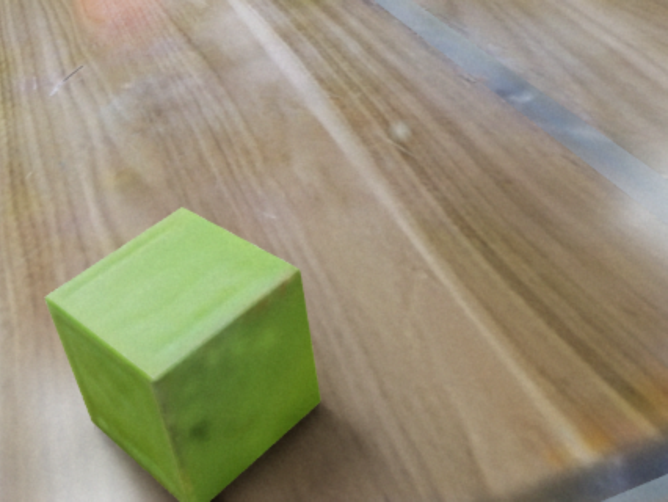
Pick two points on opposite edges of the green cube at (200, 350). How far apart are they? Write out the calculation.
Real span: about 7.6 cm
Opposite edges: (112, 252), (279, 438)
Apparent span = sqrt((279 - 112)^2 + (438 - 252)^2) = 250 px
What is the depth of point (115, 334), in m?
0.23
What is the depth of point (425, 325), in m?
0.29
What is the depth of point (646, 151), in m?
0.35
